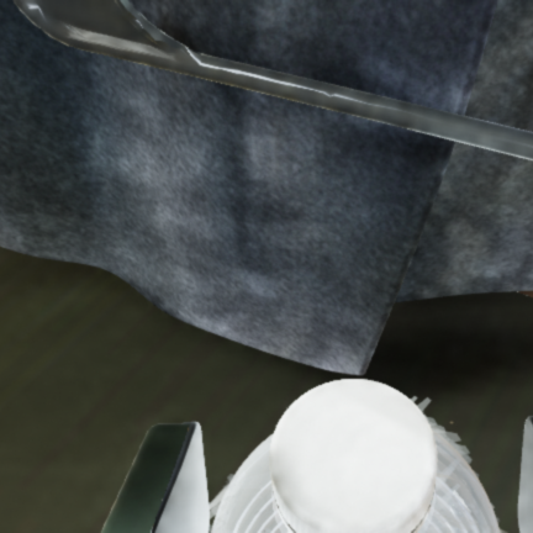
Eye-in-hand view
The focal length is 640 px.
In the approach direction, what's the distance between the fingertips and the hanger @ (98, 27)?
(A) 17 centimeters
(B) 12 centimeters
-> (B) 12 centimeters
In the approach direction, what's the distance between the fingertips and the spot at pixel (501, 174)?
(A) 11 centimeters
(B) 21 centimeters
-> (B) 21 centimeters
In the approach direction, what's the distance between the fingertips and the spot at pixel (42, 426)?
(A) 56 centimeters
(B) 95 centimeters
(C) 19 centimeters
(D) 33 centimeters
-> (C) 19 centimeters
What side-to-side motion aligns the claw with the hanger @ (98, 27)?
(A) right 8 centimeters
(B) left 8 centimeters
-> (B) left 8 centimeters
by how far is the hanger @ (98, 27) above or below the gripper axis in the wrist cam image
(A) down 6 centimeters
(B) up 6 centimeters
-> (B) up 6 centimeters
